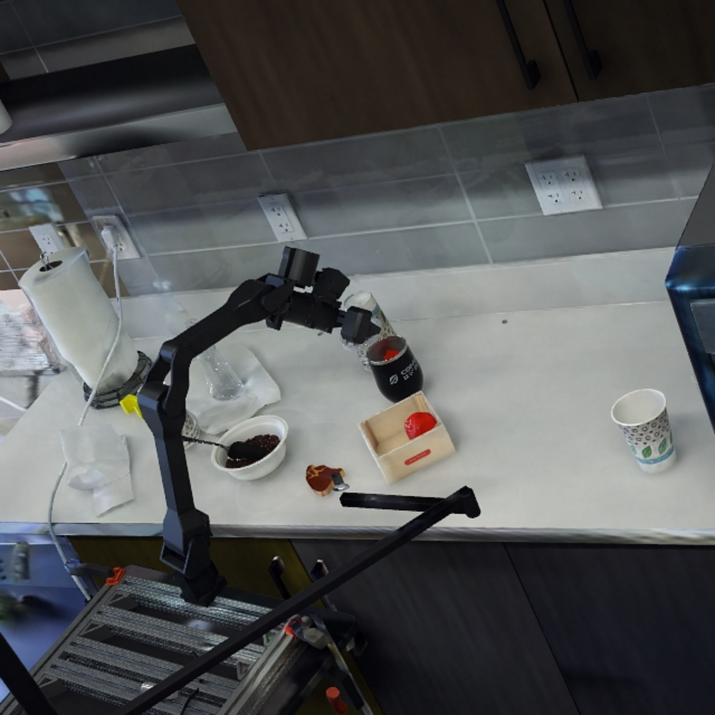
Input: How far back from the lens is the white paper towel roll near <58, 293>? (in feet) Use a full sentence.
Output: Looking through the camera, the white paper towel roll near <58, 293> is about 10 feet away.
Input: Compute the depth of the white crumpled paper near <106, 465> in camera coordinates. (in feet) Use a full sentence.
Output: The camera is separated from the white crumpled paper near <106, 465> by 10 feet.
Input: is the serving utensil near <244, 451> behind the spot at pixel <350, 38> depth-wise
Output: yes
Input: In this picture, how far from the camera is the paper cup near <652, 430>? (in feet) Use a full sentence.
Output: Along the camera's viewing axis, the paper cup near <652, 430> is 8 feet out.
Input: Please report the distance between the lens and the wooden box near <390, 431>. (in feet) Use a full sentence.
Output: The distance from the camera to the wooden box near <390, 431> is 9 feet.
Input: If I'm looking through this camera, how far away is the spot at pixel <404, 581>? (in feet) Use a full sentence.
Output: In this image, the depth of the spot at pixel <404, 581> is roughly 9 feet.
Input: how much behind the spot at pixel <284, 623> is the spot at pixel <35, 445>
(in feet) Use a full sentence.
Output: Compared with the spot at pixel <284, 623>, the spot at pixel <35, 445> is farther from the lens by 2 feet.
